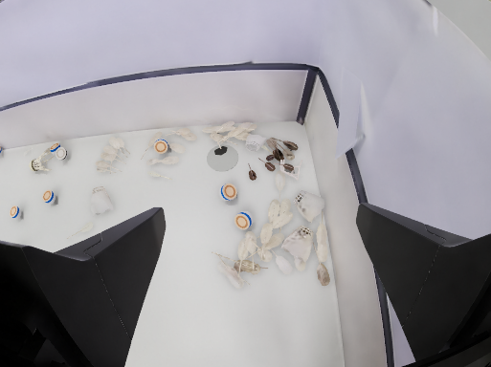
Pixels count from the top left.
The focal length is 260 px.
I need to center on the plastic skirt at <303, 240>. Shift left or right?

right

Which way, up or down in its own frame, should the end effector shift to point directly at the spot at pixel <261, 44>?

up

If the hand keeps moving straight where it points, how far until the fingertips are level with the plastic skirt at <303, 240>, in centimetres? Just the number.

21

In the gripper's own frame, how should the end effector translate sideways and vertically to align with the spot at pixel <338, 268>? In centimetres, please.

12 to the right, 19 down

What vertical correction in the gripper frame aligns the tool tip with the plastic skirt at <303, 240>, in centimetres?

16 down

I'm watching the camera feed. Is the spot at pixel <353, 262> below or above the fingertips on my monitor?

below

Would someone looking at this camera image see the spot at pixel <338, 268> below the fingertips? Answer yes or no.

yes

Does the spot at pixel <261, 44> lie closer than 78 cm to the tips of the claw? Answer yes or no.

yes

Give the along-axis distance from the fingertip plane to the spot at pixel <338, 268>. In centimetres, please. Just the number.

18

